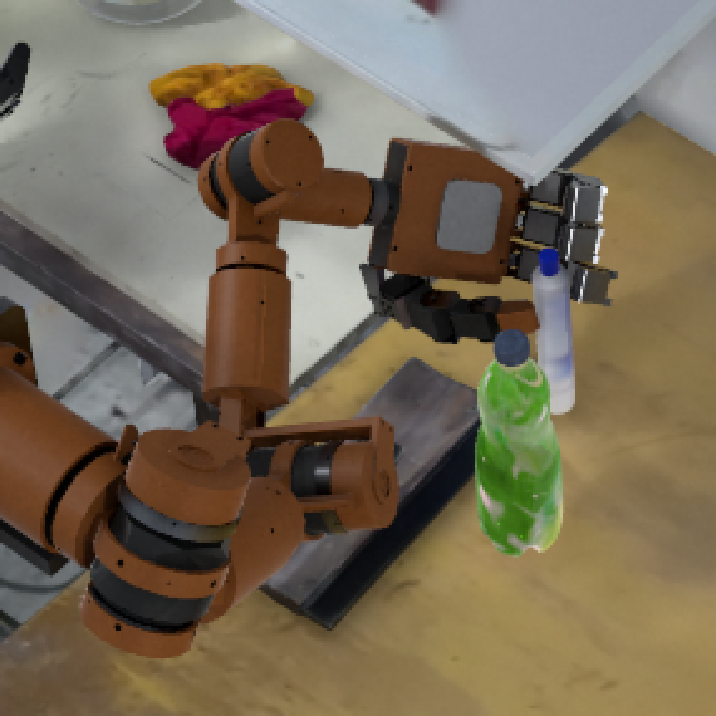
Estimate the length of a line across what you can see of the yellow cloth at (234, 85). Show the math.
Actual size ≈ 13.7 cm
Edge pixels: (148, 85), (291, 85)
Apparent size = 291 - 148 = 143 px
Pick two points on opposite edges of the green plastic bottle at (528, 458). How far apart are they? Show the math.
Actual size ≈ 7.4 cm
Edge pixels: (474, 458), (559, 458)
Apparent size = 559 - 474 = 85 px
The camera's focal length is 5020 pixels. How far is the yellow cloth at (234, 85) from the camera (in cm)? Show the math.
Depth = focal length · actual size / apparent size = 5020 · 13.7 / 143 = 480.9 cm
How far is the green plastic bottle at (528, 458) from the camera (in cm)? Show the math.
Depth = focal length · actual size / apparent size = 5020 · 7.4 / 85 = 437.0 cm
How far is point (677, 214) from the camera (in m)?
4.685
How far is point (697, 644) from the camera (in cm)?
437.9
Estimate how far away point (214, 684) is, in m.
4.377
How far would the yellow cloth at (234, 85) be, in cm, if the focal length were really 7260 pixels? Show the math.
Depth = focal length · actual size / apparent size = 7260 · 13.7 / 143 = 695.5 cm
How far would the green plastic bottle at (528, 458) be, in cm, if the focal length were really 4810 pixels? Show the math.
Depth = focal length · actual size / apparent size = 4810 · 7.4 / 85 = 418.8 cm
